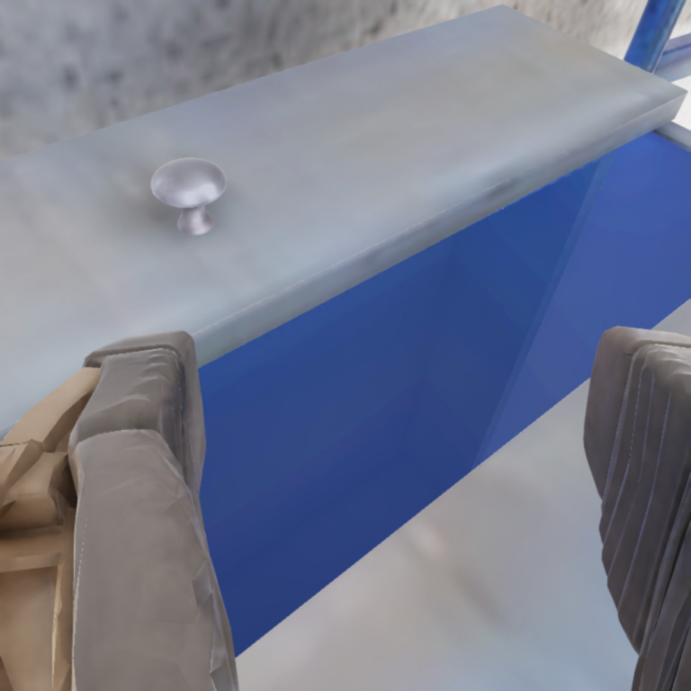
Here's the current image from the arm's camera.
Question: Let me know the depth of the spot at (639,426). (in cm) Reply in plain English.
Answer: It's roughly 8.2 centimeters from the lens.

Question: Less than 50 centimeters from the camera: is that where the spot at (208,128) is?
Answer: yes

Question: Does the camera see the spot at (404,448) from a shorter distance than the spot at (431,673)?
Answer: no

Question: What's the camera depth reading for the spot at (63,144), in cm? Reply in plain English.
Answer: I'd estimate 29.2 centimeters.

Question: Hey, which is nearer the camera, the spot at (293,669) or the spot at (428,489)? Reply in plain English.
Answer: The spot at (293,669) is closest.

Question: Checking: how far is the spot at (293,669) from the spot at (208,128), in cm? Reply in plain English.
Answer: Close to 25.4 centimeters.

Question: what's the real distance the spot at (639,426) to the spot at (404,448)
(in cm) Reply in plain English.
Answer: I'd say 70.7 centimeters.

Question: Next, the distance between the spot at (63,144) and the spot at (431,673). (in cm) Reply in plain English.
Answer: ~27.6 centimeters

